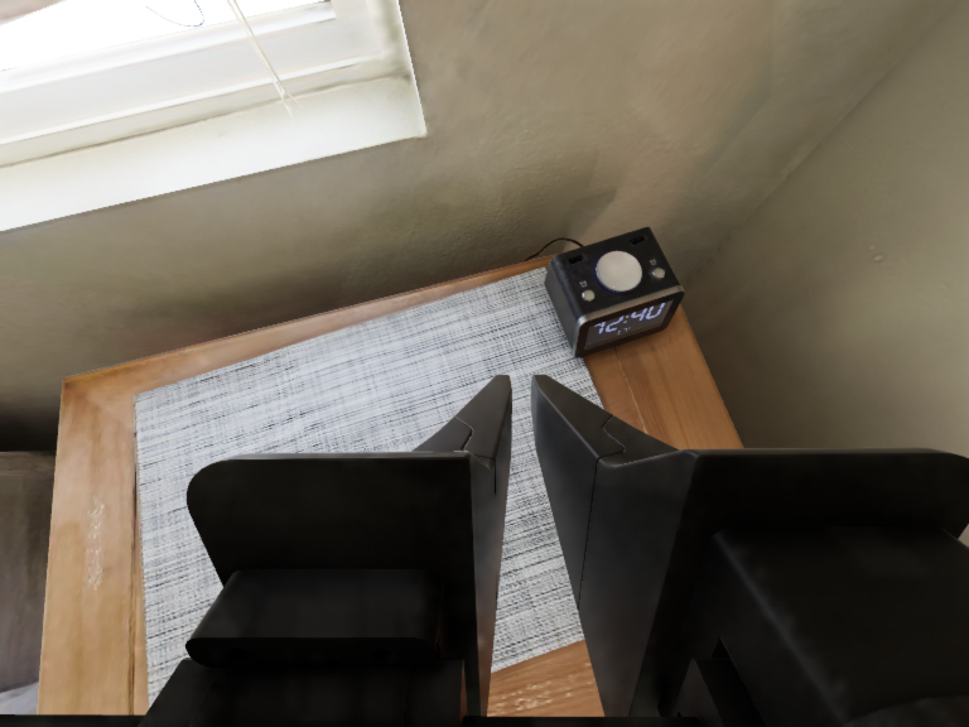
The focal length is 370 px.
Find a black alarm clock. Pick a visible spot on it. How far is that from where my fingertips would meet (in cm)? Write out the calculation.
Where the fingertips would meet: at (520, 392), depth ≈ 11.1 cm
Black alarm clock: at (602, 285), depth ≈ 32.3 cm
Ahead = object depth - fingertip depth = 32.3 - 11.1 = 21.2 cm
Right of the fingertips ≈ 9.1 cm
Down from the fingertips ≈ -7.5 cm
Total distance = √(ahead² + right² + down²) = √(21.2² + 9.1² + (-7.5)²) = 24.3 cm
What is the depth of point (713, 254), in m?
0.69
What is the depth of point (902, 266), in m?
0.41
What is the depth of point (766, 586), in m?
0.03
